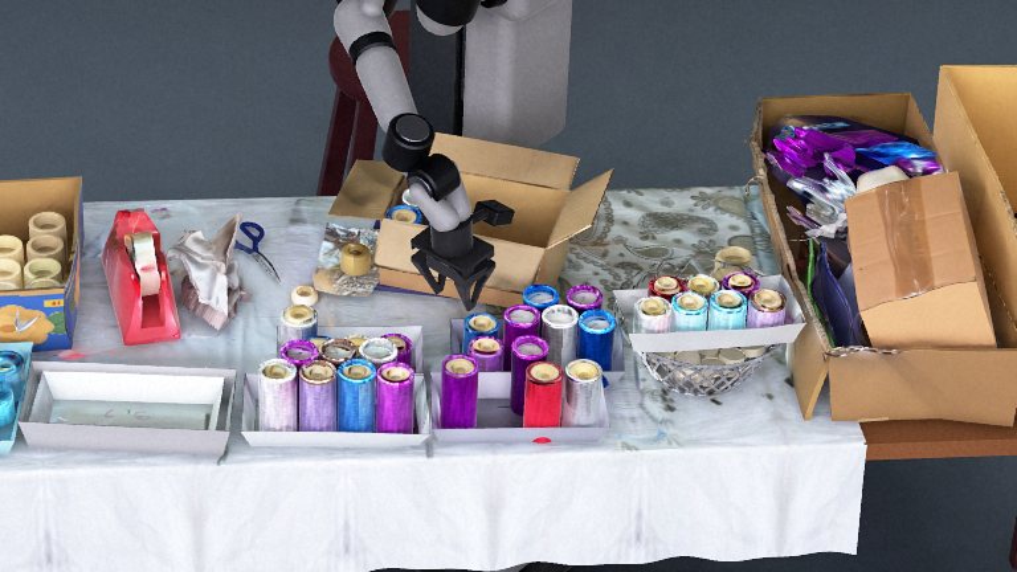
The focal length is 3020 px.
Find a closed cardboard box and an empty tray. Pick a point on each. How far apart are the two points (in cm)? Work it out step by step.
Closed cardboard box: at (915, 294), depth: about 418.3 cm
Empty tray: at (111, 442), depth: about 415.4 cm
Offset in the image plane: about 112.7 cm
Depth offset = 418.3 - 415.4 = 2.9 cm
Straight-line distance = sqrt(offset in the image plane^2 + depth offset^2) = sqrt(112.7^2 + 2.9^2) = 112.7 cm
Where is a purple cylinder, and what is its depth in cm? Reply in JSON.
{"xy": [465, 385], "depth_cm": 416.7}
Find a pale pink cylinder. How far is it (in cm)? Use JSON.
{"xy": [280, 399], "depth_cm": 414.9}
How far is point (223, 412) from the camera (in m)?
4.243
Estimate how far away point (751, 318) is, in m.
4.249
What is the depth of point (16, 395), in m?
4.236
